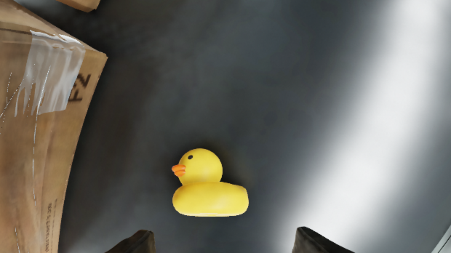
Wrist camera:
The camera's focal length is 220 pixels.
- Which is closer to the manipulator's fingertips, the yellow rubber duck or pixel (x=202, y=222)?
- The yellow rubber duck.
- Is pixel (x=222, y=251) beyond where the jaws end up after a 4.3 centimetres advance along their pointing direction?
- Yes.
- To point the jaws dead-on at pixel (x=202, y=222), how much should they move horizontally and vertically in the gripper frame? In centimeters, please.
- Left: 1.4 centimetres, down: 2.7 centimetres.
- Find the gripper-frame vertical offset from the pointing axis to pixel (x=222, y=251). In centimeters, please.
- Down: 5.6 centimetres.
